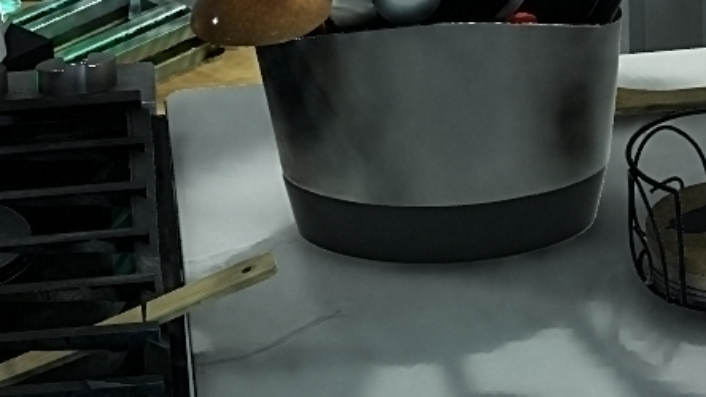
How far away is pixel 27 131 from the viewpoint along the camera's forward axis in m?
2.696

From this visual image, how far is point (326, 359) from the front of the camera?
244.2cm

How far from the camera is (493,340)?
2.452 metres

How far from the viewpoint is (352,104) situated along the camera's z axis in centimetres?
248.3

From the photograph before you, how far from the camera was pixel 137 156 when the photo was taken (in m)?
2.621

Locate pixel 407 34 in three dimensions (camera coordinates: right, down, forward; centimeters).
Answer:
(3.1, -9.3, 245.3)

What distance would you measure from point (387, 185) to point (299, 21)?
18.0cm

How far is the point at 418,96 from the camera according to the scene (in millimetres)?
2472

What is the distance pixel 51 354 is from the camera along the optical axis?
2.447 metres

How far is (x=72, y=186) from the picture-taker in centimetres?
258.0

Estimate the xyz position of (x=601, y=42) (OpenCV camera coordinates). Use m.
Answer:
(0.142, -0.090, 2.487)

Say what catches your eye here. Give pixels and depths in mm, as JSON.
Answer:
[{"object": "round wire holder", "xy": [633, 167], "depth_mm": 2449}, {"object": "brown wooden ladle", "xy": [299, 10], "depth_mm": 2359}, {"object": "wooden cooking spoon", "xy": [643, 99], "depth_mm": 2691}]
